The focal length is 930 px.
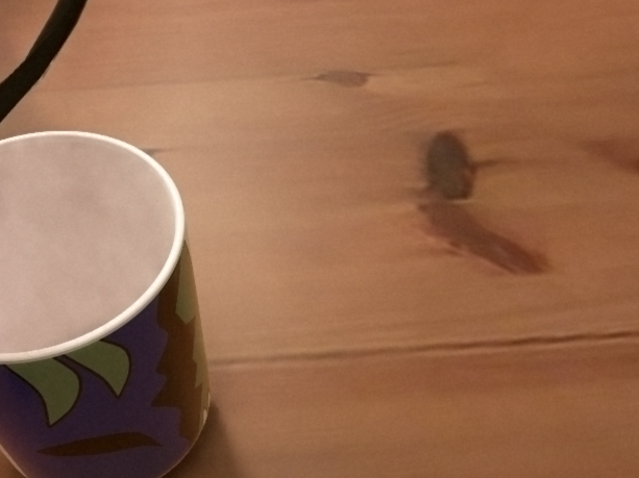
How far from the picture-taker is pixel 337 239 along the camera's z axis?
14.92 inches

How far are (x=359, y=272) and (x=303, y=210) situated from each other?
4.0cm

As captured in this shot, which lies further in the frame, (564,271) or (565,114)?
(565,114)

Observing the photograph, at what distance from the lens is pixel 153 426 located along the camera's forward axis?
0.902 feet

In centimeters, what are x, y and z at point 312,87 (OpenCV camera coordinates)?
(-0.3, -7.0, 43.9)

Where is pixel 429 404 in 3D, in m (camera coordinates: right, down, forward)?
(0.040, 0.059, 0.327)

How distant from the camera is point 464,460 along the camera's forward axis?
31.2 centimetres

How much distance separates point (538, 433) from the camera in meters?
0.32

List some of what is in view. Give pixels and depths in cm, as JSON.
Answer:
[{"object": "patterned cup", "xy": [82, 218], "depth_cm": 30.2}]

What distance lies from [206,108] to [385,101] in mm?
82

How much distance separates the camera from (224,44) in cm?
46.1

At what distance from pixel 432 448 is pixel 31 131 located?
0.23 meters

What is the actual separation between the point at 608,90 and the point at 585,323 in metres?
0.13

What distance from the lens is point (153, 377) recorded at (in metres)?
0.26

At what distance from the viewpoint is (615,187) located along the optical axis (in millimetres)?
391

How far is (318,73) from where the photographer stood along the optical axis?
44.5cm

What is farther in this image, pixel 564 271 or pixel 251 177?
pixel 251 177
